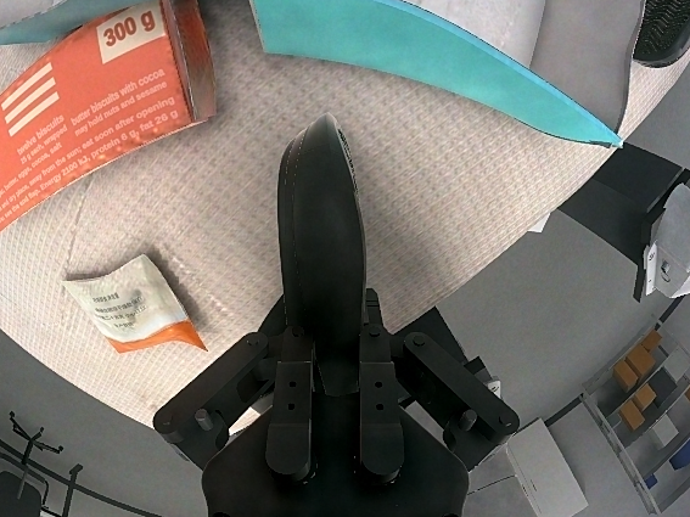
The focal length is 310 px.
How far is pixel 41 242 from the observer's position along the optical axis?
179 mm

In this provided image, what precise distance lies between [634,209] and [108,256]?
0.663m

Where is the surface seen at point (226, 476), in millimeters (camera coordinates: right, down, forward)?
(-35, 64, 70)

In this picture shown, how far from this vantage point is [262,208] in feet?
0.694

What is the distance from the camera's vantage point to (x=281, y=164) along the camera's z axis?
112 millimetres

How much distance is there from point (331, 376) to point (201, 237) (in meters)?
0.146

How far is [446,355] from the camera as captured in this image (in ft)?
0.370

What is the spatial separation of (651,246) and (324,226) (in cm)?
51.8

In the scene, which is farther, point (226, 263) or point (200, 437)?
point (226, 263)

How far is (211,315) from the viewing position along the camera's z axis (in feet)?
0.822

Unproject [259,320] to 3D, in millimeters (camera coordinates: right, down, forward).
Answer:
(-76, 55, 262)

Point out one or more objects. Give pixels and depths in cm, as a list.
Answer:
- orange snack box (115, 108): 11.6 cm

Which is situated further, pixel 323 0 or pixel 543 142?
pixel 543 142

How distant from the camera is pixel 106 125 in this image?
0.119 meters

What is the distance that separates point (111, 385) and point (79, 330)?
0.308ft

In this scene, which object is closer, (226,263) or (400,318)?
(226,263)

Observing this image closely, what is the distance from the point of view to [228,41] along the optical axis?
0.148 m

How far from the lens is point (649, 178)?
0.311 metres
